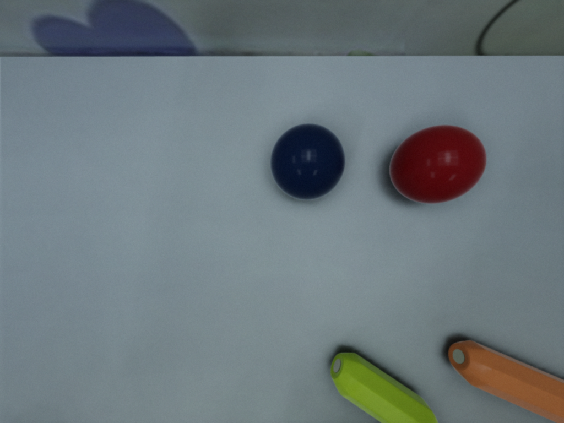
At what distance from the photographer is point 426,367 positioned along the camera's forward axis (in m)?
0.101

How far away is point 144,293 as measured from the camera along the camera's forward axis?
0.109 metres

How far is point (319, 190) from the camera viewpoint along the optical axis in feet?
0.266

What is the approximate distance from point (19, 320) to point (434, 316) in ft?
0.754

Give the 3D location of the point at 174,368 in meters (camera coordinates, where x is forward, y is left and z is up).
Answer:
(0.107, 0.059, -0.086)

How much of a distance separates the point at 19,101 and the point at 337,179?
0.626 ft

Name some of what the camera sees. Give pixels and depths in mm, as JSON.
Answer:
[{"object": "dark blue ball", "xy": [308, 157], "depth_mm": 74}, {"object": "red ball", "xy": [442, 177], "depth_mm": 75}, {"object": "orange stick", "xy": [535, 390], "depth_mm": 83}, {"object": "yellow green stick", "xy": [376, 391], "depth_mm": 86}]

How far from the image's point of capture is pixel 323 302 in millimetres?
105

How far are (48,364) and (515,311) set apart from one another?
0.831 ft

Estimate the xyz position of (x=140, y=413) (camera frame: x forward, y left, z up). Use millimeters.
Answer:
(106, 77, -110)

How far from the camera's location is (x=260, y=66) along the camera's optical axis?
0.112 m

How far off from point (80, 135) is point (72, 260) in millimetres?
72

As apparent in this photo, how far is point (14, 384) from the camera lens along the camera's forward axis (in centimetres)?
11.0

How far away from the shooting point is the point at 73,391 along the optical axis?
108 millimetres

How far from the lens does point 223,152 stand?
0.111 m
